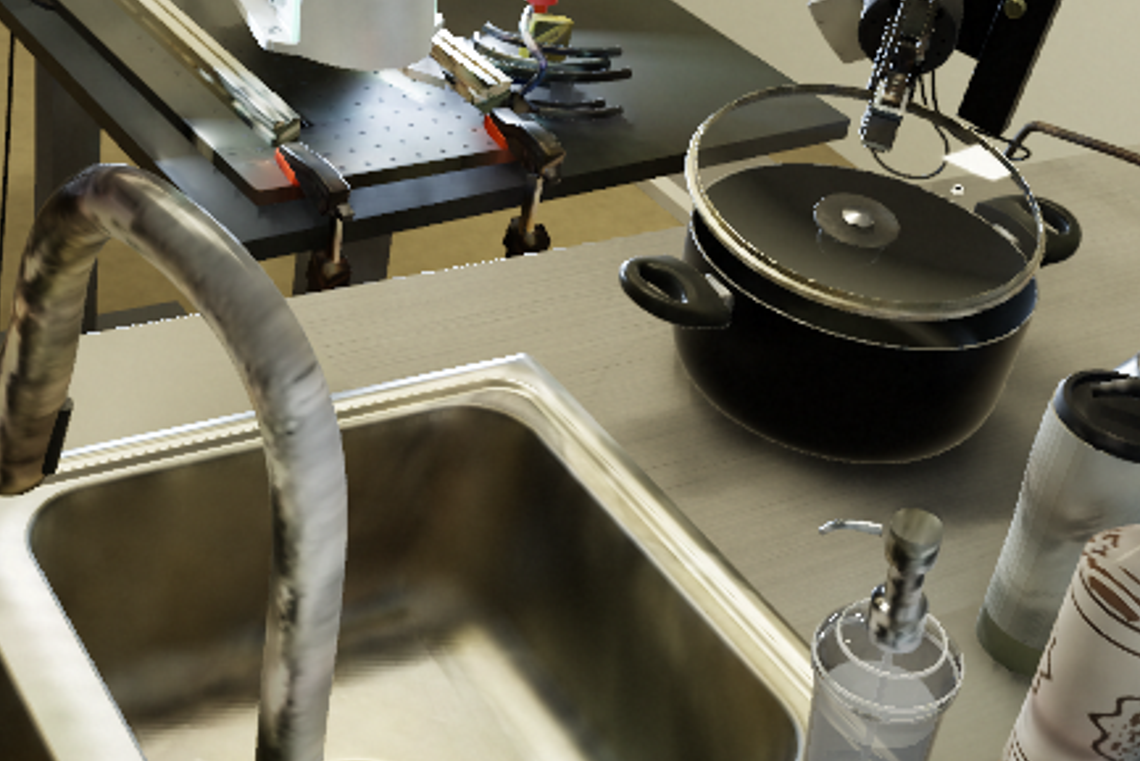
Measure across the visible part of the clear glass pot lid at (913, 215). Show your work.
Actual span ~ 24.9 cm
Edges: (687, 151), (1042, 252)
Span in the image = sqrt((1042 - 687)**2 + (252 - 151)**2) = 369 px
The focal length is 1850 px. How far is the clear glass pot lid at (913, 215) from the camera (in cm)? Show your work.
Depth = focal length * actual span / span in the image = 1850 * 24.9 / 369 = 124.8 cm
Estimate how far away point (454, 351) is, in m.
1.292
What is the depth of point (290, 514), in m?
0.645
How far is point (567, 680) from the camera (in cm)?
124.3
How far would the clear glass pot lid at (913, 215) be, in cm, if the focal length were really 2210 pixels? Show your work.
Depth = focal length * actual span / span in the image = 2210 * 24.9 / 369 = 149.1 cm
